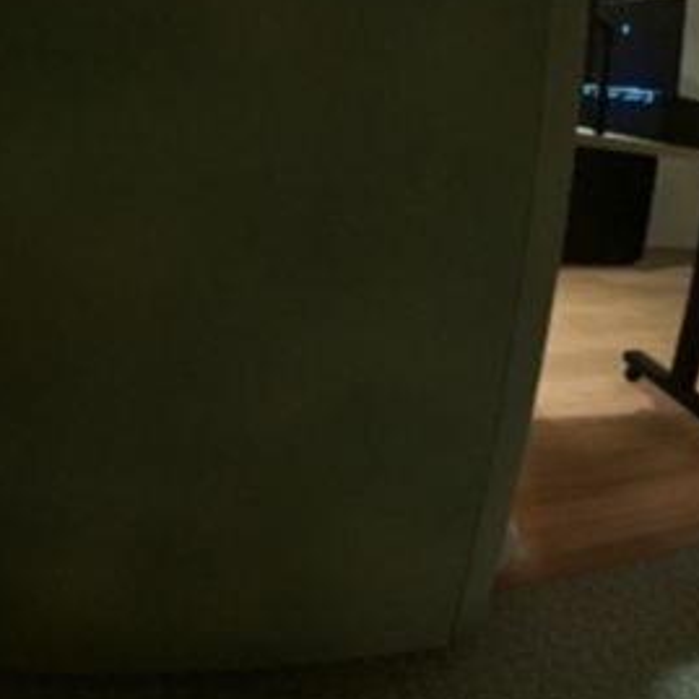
### Give me the range from the camera to the surface at (627, 588). Answer in millimeters. Digits only.
1225

### how far away is the surface at (268, 126) from the surface at (479, 411)
Answer in millimeters. Digits only.
479

### Estimate how far from the lens the surface at (365, 339) is. Answer in millimeters. Digits only.
812

### is the surface at (396, 318) closer than 600 mm to the camera
no

### What is the direct line distance between the surface at (396, 318) and the surface at (365, 339), in millimeters? Digits only.
47

